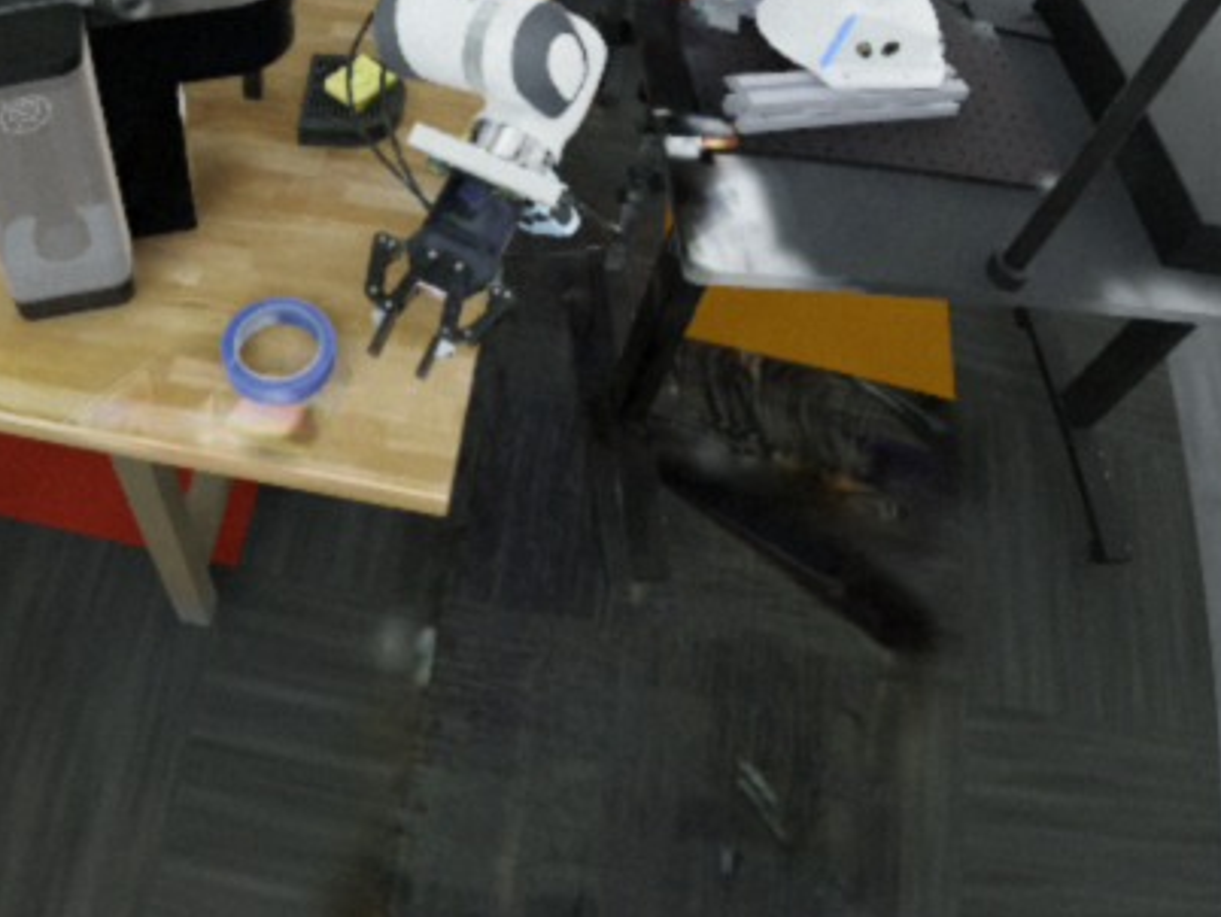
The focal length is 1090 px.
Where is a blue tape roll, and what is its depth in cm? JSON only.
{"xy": [241, 326], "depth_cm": 95.1}
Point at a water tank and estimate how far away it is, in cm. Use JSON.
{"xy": [4, 147], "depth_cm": 75.0}
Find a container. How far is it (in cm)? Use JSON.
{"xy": [56, 44], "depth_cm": 70.6}
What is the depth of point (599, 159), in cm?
215.6
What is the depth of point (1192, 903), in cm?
161.8
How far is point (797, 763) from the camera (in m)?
1.64
